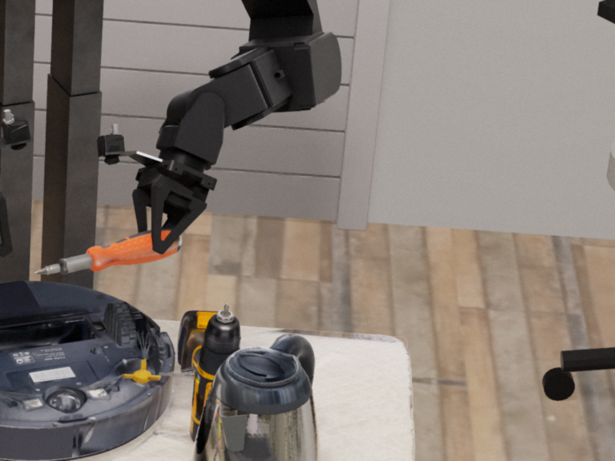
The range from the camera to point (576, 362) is 444cm.
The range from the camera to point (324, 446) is 296cm.
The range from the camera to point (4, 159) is 324cm.
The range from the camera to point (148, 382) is 295cm.
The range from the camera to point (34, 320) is 303cm.
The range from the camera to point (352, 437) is 298cm.
